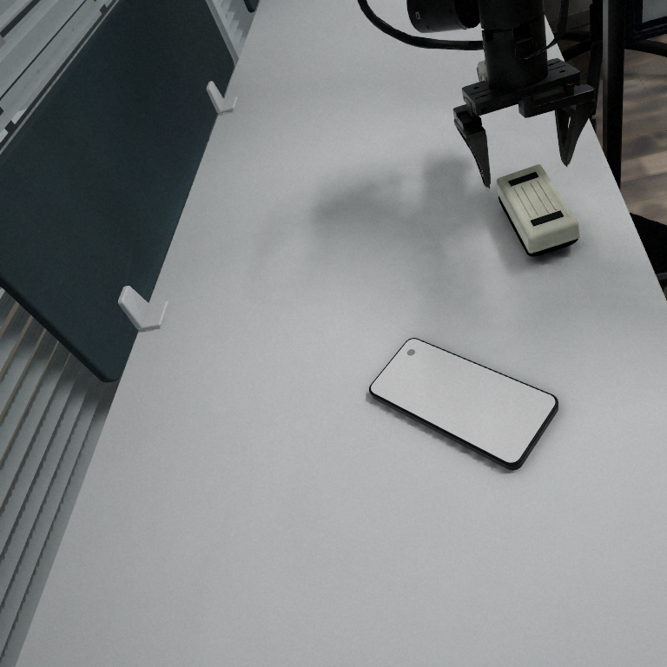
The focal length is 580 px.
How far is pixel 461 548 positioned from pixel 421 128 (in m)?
0.61

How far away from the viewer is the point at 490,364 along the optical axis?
545 millimetres

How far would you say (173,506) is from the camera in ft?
1.84

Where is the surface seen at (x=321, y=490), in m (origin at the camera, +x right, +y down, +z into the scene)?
(-0.010, 0.140, 0.519)

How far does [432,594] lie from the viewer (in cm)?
43.3

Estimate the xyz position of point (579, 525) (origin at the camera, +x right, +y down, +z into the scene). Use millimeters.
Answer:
(181, 142, 429)

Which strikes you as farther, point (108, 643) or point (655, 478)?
point (108, 643)

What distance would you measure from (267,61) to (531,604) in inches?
44.37

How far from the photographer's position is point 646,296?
536 mm

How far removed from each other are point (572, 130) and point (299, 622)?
52.4 cm

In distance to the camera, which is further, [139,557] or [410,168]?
[410,168]

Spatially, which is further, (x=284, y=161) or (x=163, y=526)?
(x=284, y=161)

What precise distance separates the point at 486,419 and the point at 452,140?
455 millimetres

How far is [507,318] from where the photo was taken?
0.57m

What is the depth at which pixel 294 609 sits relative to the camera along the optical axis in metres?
0.46

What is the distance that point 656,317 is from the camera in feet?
1.70

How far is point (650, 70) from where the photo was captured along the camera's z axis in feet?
6.64
